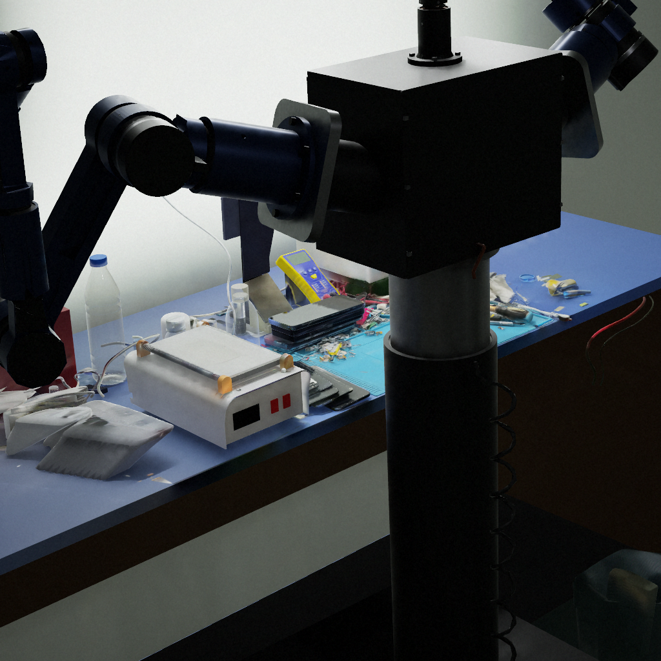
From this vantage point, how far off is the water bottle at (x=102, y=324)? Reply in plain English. Estimated at 2.55 m.
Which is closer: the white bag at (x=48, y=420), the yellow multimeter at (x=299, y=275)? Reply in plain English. Going with the white bag.
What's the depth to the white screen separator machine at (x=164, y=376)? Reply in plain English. Estimated at 2.40 m.
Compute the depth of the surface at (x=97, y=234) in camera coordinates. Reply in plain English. 1.88 m, roughly.
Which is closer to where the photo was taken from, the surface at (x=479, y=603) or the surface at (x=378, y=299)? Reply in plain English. The surface at (x=479, y=603) is closest.
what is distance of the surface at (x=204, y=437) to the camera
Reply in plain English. I'd say 2.36 m.
